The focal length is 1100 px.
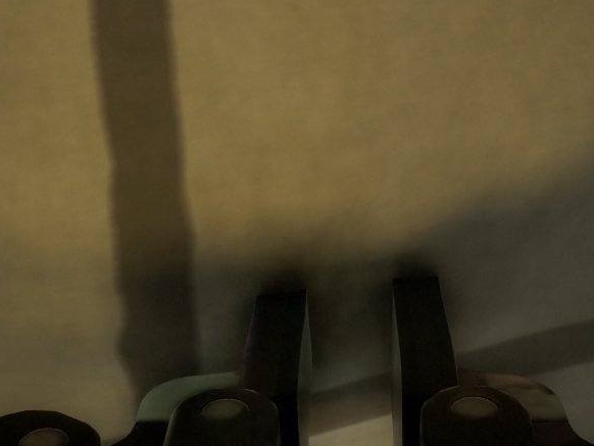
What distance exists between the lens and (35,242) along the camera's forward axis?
5.81 inches

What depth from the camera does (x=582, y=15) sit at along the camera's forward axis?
15.0 cm

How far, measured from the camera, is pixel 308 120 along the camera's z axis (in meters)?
0.146

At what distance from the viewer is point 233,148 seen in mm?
146

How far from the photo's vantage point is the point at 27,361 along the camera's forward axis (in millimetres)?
154

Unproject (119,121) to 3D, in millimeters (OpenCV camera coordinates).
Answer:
(-23, -13, 143)

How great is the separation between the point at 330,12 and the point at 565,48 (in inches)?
1.36

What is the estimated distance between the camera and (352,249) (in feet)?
0.509

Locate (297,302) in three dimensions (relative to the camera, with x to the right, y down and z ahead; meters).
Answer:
(0.000, 0.011, 0.152)

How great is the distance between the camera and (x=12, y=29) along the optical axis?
136mm

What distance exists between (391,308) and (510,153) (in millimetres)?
28

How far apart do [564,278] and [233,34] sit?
0.065m

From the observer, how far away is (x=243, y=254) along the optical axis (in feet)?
0.498

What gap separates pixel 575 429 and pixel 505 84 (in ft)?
0.217

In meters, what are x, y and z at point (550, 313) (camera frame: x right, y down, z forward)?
(0.039, 0.014, 0.170)

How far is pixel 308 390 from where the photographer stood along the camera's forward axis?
14.3cm
